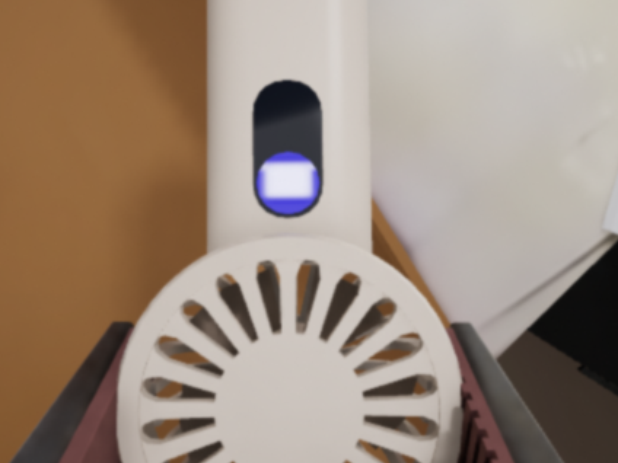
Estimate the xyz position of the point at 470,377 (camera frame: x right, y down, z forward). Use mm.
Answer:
(28, 25, 90)

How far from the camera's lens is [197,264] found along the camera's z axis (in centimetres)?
9.0

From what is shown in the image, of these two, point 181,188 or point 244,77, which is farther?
point 181,188

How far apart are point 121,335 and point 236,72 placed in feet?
0.180

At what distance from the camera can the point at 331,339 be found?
8.9 cm

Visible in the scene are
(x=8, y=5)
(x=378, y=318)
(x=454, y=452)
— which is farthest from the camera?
(x=8, y=5)

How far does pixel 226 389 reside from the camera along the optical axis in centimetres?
8.8

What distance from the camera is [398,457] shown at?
11.1 cm

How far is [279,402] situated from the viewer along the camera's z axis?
8.8 centimetres

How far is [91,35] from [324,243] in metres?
0.182

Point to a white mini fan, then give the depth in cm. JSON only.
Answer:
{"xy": [257, 406], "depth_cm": 8.8}

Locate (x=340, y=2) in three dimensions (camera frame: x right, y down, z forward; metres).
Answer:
(0.006, -0.044, 0.101)

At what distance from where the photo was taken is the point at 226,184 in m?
0.098

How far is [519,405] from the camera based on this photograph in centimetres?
8.3

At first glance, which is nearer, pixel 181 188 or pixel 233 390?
pixel 233 390

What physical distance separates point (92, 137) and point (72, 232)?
41 mm

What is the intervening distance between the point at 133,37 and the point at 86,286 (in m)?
0.107

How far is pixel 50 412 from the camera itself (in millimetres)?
81
